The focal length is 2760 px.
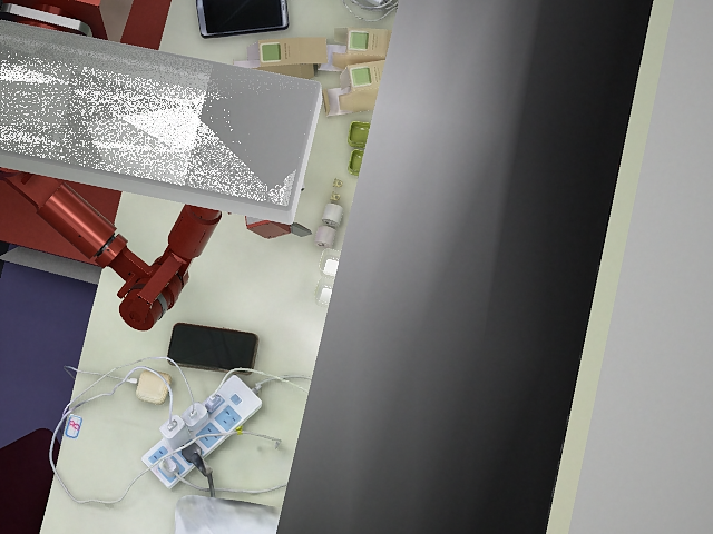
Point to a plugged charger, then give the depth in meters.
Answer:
[171, 434], 4.475 meters

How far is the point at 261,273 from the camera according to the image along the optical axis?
4645 mm

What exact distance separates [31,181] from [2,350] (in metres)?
1.12

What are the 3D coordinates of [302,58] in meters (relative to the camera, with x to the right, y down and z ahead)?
(-0.092, -0.357, 4.713)

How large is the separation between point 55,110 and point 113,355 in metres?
2.04

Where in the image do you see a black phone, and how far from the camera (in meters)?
(201,345), 4.594 meters

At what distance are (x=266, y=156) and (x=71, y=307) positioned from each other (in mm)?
2936

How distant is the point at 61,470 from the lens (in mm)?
4550

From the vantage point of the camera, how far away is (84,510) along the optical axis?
14.858ft

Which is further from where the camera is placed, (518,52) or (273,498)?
(273,498)

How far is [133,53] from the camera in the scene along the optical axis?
2.59 m

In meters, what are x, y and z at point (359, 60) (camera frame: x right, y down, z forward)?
(0.005, -0.354, 4.724)

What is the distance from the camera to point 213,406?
4.53 meters

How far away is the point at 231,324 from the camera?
181.86 inches

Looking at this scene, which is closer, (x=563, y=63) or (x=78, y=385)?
(x=563, y=63)

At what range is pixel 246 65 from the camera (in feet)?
15.61

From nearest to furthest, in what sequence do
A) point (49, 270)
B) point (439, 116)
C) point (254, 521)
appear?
point (439, 116) → point (254, 521) → point (49, 270)

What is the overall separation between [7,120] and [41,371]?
2825mm

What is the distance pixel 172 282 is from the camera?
434.7 centimetres
